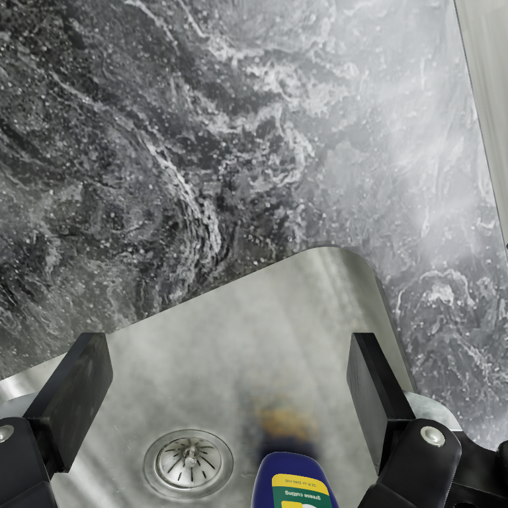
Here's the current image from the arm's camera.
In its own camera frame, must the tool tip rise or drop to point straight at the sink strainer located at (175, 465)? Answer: In the picture, down.
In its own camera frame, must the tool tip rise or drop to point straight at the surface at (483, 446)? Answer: In the picture, down.
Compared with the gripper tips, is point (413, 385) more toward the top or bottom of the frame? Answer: Point (413, 385) is closer to the bottom edge than the gripper tips.
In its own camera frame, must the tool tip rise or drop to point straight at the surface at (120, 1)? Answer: In the picture, up.
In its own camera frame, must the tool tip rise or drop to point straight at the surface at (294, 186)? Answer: In the picture, up.
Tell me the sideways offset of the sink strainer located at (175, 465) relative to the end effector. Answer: 9.7 centimetres to the left, roughly.
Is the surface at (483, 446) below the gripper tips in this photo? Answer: Yes.
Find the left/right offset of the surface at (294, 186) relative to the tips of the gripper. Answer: Close to 3.3 centimetres to the right.
